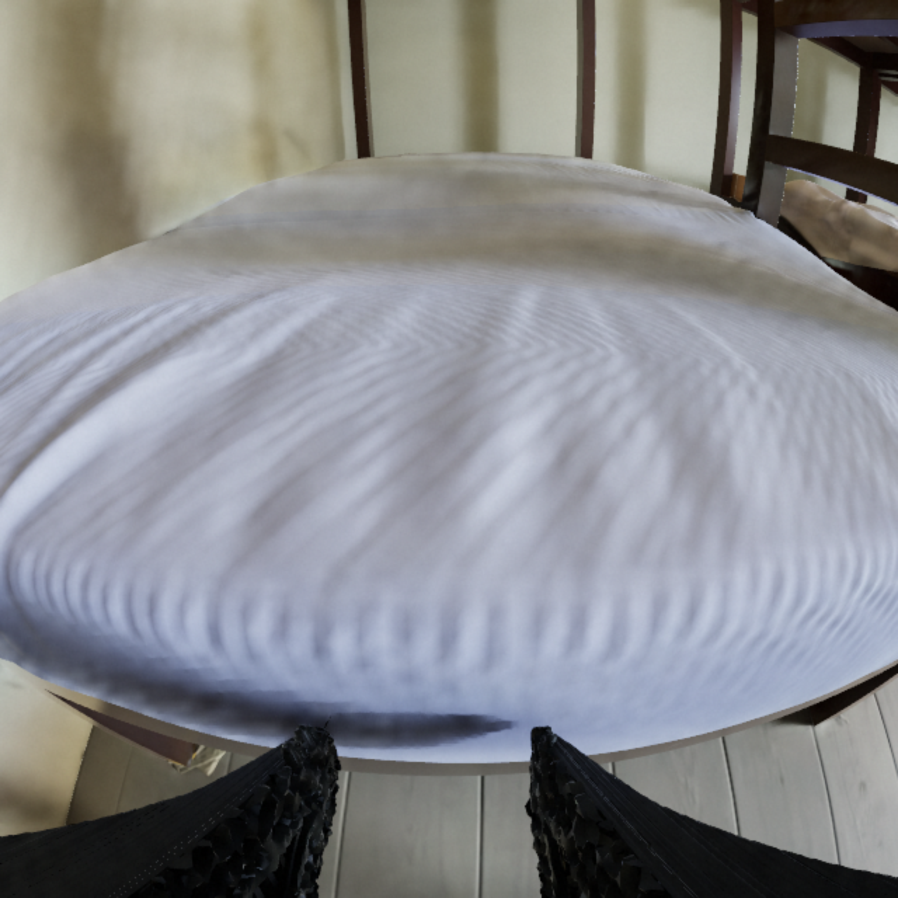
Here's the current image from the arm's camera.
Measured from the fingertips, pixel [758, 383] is 5 in away.
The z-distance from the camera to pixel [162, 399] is 4 in.
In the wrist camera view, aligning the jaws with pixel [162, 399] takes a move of 3 in to the left and 3 in up.
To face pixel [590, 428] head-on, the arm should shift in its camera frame up.
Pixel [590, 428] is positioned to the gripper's right.
